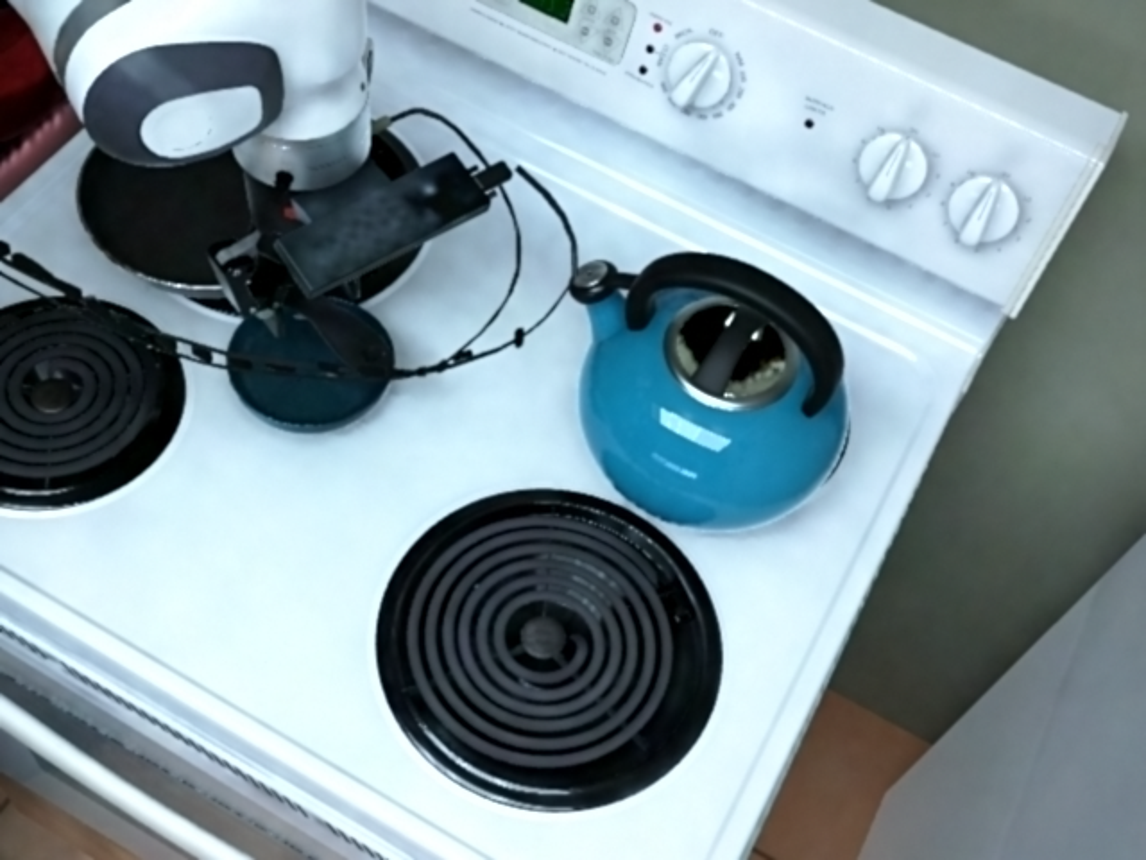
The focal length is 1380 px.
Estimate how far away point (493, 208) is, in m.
1.187
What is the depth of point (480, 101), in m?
1.231
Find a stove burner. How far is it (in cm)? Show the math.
Location: (539, 644)
Edges: (415, 597), (668, 679)
Span in the image = √((668 - 415)² + (679 - 597)²) = 266 px
Actual span ≈ 18.6 cm
Distance from the camera = focal length × actual span / span in the image = 1380 × 18.6 / 266 = 96.5 cm
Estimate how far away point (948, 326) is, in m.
1.153
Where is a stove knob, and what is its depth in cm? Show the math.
Location: (996, 203)
Edges: (951, 219), (1016, 197)
Span in the image = √((1016 - 951)² + (219 - 197)²) = 69 px
Actual span ≈ 4.8 cm
Distance from the camera = focal length × actual span / span in the image = 1380 × 4.8 / 69 = 96.0 cm
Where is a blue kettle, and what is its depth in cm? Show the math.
Location: (783, 452)
Edges: (703, 252), (721, 532)
Span in the image = √((721 - 703)² + (532 - 252)²) = 281 px
Actual span ≈ 20.2 cm
Distance from the camera = focal length × actual span / span in the image = 1380 × 20.2 / 281 = 99.2 cm
